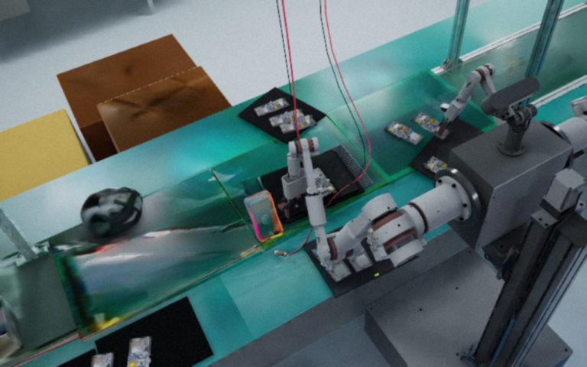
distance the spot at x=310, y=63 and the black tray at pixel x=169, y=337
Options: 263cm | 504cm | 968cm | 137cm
263cm
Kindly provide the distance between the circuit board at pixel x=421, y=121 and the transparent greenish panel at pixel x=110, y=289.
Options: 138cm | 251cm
138cm
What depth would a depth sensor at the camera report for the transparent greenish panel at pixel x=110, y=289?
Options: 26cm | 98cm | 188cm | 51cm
188cm
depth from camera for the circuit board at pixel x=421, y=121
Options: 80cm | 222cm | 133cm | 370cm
222cm
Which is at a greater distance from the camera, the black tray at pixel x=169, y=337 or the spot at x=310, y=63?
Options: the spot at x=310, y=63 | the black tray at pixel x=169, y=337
the spot at x=310, y=63
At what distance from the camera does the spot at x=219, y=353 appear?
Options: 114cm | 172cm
172cm
